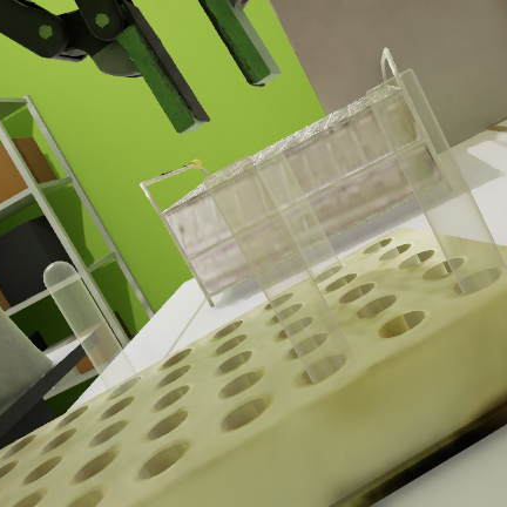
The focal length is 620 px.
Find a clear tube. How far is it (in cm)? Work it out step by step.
Pixel: (459, 218)
Opposite edges: (388, 79), (488, 286)
Apparent size = √((488 - 388)² + (286 - 79)²) = 230 px
Physical size ≈ 5.1 cm
Distance = focal length · physical size / apparent size = 620 · 5.1 / 230 = 13.7 cm
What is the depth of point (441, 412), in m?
0.132
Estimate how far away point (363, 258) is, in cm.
22.4
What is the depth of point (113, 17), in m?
0.204
